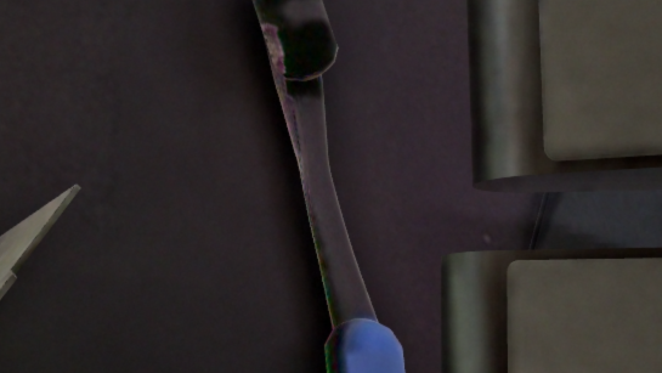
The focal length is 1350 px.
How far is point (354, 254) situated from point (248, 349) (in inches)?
1.36

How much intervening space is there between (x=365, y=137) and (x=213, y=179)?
41 millimetres

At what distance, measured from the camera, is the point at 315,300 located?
245 millimetres

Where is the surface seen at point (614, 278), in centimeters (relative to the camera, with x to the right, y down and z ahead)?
(2.9, 0.9, 13.9)

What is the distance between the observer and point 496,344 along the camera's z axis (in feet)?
0.470

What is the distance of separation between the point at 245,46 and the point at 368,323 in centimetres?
5.9

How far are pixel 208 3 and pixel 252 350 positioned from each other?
68 mm

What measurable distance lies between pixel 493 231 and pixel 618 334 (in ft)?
0.481

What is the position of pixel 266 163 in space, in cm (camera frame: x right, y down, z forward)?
(-1.2, -0.4, 25.0)

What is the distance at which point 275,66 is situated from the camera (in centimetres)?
25.0

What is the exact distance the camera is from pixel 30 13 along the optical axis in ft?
0.745

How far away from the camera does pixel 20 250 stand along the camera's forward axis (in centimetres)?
16.2

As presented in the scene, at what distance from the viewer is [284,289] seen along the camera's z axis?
9.50 inches

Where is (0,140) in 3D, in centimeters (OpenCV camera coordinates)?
(-5.3, -0.7, 21.4)

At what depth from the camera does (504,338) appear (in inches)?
5.64

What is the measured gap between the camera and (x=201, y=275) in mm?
230

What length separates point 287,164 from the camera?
25.3cm
